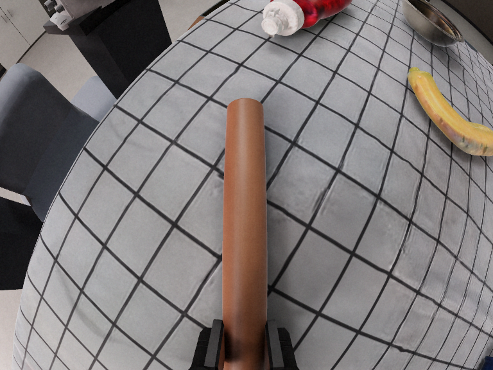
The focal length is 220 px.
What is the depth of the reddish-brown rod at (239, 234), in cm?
12.2
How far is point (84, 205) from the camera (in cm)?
14.0
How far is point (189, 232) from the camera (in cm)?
13.8
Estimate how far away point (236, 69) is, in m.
0.17
